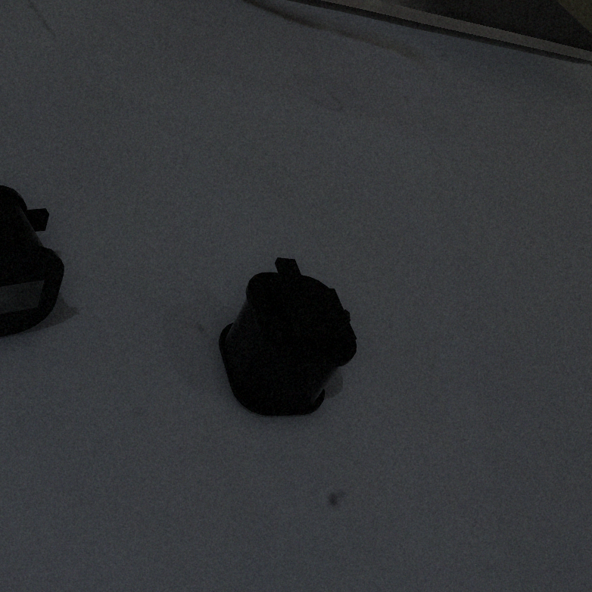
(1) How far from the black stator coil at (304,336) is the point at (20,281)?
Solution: ~6.0 cm
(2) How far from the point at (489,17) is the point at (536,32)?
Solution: ~3.7 cm
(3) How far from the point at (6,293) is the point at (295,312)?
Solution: ~6.0 cm
